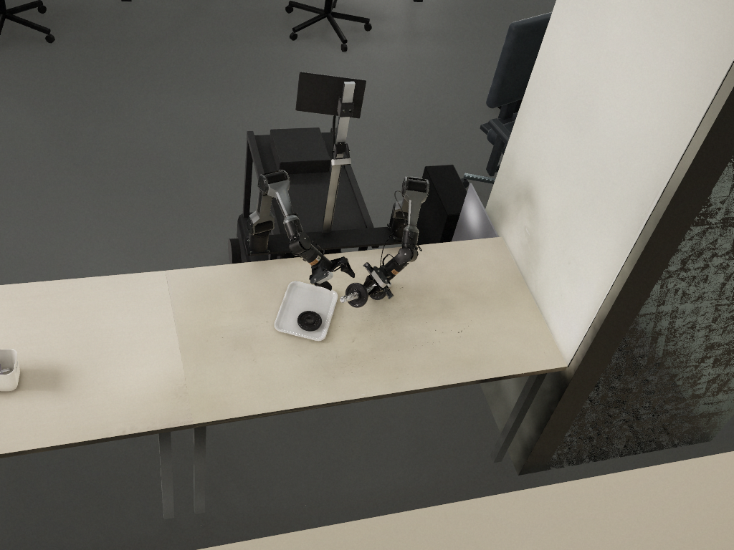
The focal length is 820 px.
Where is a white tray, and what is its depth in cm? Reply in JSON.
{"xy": [293, 303], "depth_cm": 315.6}
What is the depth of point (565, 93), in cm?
299.3
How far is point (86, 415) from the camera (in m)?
2.701
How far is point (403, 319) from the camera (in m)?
3.193
